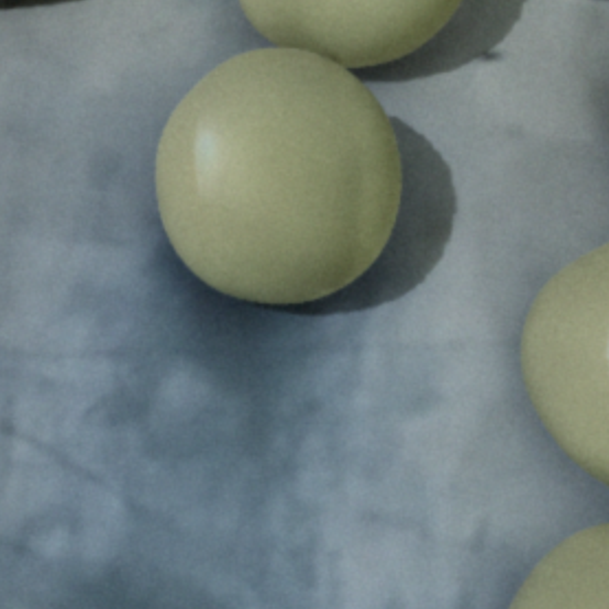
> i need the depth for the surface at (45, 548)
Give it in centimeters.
18.5 centimeters
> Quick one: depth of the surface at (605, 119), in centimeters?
25.2 centimeters
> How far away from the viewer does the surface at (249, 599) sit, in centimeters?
18.8 centimeters
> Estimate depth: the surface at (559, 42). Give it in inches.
10.2 inches
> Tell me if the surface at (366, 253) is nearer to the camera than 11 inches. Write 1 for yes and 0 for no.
1
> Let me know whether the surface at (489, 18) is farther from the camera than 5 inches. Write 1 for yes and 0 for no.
1
